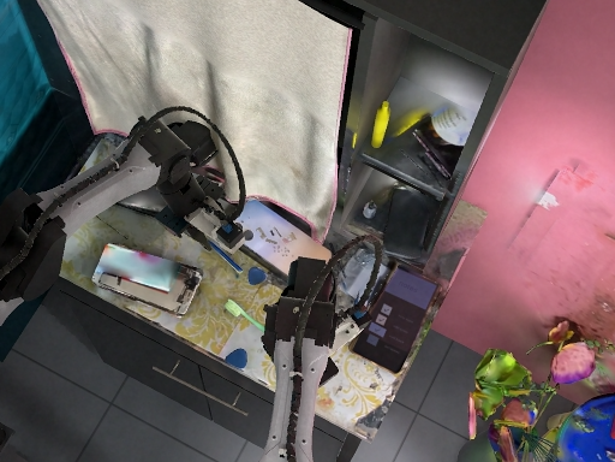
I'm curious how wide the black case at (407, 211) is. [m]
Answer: Around 0.06 metres, I'd say.
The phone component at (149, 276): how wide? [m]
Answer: I'd estimate 0.07 metres.
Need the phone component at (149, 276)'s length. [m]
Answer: Roughly 0.16 metres at its longest.
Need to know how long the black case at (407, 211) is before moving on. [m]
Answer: That's around 0.11 metres.
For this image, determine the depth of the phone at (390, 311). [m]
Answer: 1.67 metres, roughly.
